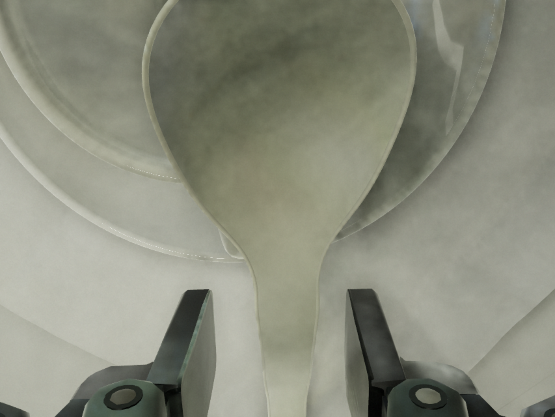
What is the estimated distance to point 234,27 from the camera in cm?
6.6

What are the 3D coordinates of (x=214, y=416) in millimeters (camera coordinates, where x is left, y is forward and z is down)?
(20, 165, 66)

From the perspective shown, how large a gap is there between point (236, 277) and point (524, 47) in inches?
3.82

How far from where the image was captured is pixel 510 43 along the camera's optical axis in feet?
0.42

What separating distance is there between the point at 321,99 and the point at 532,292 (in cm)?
9.7

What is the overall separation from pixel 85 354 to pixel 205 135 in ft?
0.37

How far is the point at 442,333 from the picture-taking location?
5.94 inches

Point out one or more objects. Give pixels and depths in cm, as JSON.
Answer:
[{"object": "cream spoon", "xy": [256, 104], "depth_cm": 7.8}]

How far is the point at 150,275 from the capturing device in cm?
15.0

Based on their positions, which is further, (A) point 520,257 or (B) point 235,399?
(B) point 235,399

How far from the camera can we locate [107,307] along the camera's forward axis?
0.502 ft

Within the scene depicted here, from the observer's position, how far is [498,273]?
0.14 m

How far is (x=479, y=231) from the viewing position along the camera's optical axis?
143 mm

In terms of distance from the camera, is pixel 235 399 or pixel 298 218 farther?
pixel 235 399

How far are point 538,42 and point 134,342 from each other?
0.14 metres

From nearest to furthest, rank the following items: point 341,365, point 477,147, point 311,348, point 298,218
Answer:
point 298,218
point 311,348
point 477,147
point 341,365

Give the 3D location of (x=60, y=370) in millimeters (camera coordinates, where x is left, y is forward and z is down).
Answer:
(68, 164, 50)

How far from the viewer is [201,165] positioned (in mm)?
80
